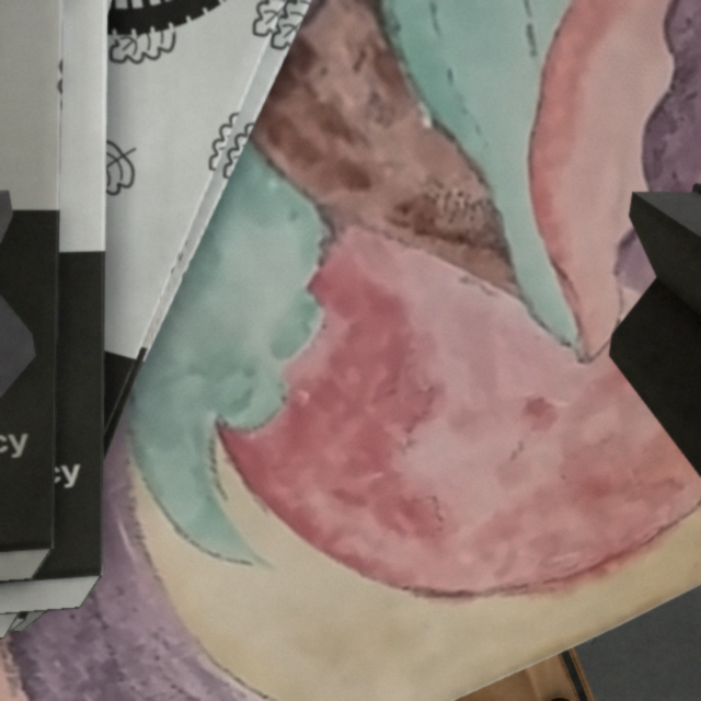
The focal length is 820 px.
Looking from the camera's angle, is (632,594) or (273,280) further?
(632,594)

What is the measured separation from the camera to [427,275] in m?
0.220

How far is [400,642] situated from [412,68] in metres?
0.170

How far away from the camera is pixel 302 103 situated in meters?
0.200

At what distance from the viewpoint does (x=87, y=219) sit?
0.175 m

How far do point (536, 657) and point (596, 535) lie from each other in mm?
47

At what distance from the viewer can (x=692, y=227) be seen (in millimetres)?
81

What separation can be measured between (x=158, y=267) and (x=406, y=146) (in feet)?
0.228

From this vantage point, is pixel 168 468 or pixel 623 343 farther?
pixel 168 468

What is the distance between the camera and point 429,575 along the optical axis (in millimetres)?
250

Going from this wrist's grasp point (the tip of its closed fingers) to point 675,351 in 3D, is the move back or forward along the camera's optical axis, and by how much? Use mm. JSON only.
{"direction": "back", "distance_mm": 20}

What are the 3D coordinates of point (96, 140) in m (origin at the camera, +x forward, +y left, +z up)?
(0.170, 0.053, 0.044)

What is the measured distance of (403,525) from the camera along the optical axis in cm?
24.3

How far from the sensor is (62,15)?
0.526 ft

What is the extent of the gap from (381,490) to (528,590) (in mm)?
63

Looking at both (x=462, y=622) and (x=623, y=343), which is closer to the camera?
(x=623, y=343)

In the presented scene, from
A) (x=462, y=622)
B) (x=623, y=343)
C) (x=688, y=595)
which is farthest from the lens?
(x=688, y=595)

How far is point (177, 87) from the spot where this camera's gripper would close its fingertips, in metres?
0.098

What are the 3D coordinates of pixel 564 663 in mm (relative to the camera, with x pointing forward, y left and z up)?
(837, -220, -321)

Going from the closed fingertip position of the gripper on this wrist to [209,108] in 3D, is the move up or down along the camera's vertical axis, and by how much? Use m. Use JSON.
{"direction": "up", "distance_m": 0.043}

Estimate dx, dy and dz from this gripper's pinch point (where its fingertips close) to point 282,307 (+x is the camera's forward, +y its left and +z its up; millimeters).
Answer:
(105, 15, -2)

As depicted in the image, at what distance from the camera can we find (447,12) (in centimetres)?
20.0

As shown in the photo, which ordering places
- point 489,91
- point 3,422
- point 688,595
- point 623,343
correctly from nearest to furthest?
point 623,343, point 3,422, point 489,91, point 688,595

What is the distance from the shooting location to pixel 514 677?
4.054 ft

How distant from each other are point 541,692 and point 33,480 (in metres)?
1.231

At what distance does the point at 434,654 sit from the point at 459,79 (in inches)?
6.84

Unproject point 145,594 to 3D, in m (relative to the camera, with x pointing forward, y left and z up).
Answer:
(0.233, 0.059, -0.070)
